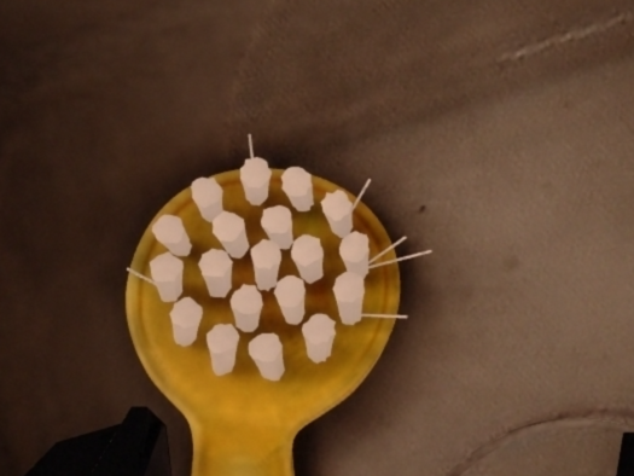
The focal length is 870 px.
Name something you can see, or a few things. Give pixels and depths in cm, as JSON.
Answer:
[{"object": "yellow brush", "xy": [209, 312], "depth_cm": 12.7}]

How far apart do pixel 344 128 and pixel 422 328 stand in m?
0.04

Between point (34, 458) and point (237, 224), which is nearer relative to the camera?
point (237, 224)

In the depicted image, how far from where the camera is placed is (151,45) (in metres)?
0.14

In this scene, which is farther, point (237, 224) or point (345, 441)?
point (345, 441)

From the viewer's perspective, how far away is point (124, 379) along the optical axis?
0.470 feet

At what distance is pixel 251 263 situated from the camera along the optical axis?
130 mm

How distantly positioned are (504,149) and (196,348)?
58 millimetres

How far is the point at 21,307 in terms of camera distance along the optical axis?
0.474 feet

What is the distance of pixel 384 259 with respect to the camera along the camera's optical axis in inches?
5.16

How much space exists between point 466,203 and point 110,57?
62mm

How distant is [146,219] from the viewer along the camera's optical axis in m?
0.14

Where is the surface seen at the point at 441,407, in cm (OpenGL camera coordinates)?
(2.0, -2.7, -14.0)

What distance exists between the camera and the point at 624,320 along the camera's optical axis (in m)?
0.14

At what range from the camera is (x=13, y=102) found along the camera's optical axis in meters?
0.14

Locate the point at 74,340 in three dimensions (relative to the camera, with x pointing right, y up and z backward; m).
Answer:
(-0.040, -0.017, -0.144)

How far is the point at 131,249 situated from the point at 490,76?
0.07 metres
